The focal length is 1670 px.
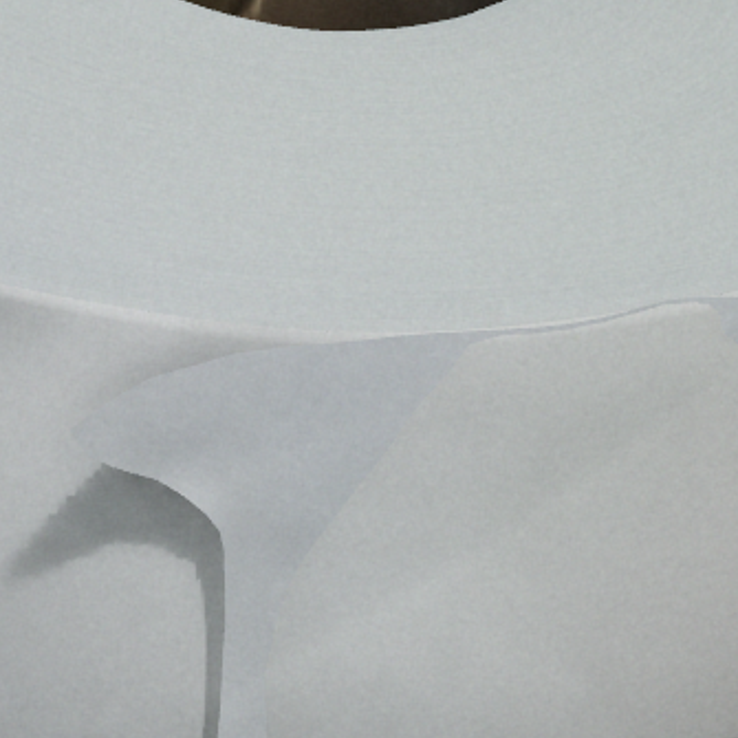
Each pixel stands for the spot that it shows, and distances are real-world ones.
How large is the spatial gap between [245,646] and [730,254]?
0.154 feet

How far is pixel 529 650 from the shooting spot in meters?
0.135

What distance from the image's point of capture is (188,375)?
4.32 inches

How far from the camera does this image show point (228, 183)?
0.415ft

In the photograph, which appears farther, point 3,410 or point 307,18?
point 307,18

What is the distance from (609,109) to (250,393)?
0.045 m

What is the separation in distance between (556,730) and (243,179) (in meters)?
0.053

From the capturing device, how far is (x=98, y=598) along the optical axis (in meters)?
0.129

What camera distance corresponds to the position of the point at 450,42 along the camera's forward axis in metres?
0.146

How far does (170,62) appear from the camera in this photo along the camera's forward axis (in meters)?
0.139

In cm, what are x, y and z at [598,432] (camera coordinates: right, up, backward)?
(1.7, -0.5, -12.5)

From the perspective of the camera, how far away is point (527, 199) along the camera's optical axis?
12.9 centimetres

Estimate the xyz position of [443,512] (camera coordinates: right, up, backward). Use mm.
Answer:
(5, -11, -125)

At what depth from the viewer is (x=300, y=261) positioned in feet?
0.394

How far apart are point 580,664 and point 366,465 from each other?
1.15 inches

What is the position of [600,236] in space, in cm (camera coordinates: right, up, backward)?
(1.7, 1.0, -12.6)

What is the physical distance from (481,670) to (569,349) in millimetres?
30

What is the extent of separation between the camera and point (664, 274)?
0.123 metres

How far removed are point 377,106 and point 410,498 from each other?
0.034 metres
